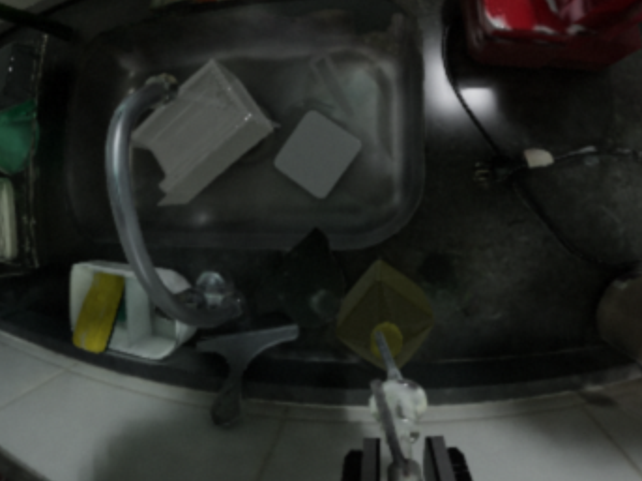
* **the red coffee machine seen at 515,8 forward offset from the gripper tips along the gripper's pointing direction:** 195 millimeters
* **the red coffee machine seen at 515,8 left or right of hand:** Right
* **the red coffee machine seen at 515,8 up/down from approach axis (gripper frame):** 276 millimeters up
